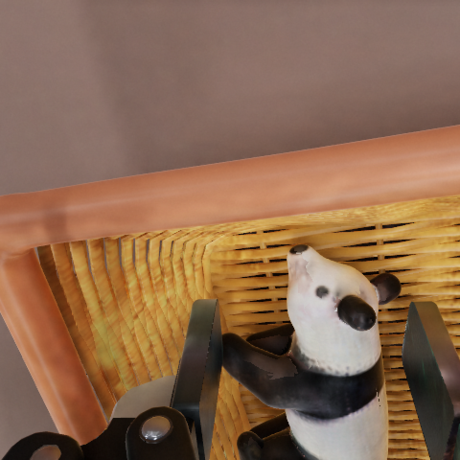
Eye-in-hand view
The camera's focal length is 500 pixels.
**Question:** Which direction, left or right, aligns the end effector with point <436, 221>?
**Answer:** Going by the photo, right.

**Question:** From what the wrist cam shows, up or down to be dead-on point <436, 221>?
**Answer:** Up, in the image.

**Question:** The gripper must shift which way to line up with point <358, 106>, left or right?
**Answer:** It's right for point <358, 106>.

